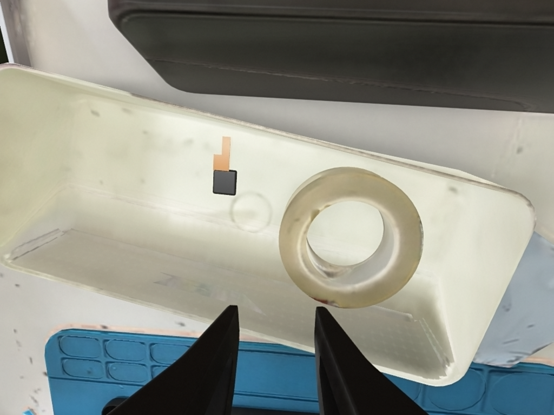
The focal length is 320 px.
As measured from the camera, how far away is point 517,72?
111mm

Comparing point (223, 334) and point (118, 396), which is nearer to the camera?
point (223, 334)

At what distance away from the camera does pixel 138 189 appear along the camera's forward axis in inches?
6.51

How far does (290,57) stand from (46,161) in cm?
12.7

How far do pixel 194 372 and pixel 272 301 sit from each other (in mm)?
93

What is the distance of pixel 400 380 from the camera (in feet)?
0.585

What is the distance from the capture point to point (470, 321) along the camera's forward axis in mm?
130

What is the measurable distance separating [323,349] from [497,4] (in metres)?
0.104

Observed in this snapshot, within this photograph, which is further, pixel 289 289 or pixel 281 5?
pixel 289 289

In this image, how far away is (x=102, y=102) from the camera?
15.7 cm

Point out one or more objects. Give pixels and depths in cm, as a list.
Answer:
- clear tape roll [311, 272]: 14.3 cm

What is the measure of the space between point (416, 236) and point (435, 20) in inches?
3.22

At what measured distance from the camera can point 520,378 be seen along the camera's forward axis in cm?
17.2

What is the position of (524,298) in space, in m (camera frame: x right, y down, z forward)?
(0.125, 0.046, 0.160)

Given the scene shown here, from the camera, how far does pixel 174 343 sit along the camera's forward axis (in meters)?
0.186

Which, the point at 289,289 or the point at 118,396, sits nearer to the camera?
the point at 289,289

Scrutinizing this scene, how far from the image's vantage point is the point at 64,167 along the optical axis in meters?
0.164

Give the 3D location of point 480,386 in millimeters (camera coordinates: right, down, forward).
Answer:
(112, 99, 175)
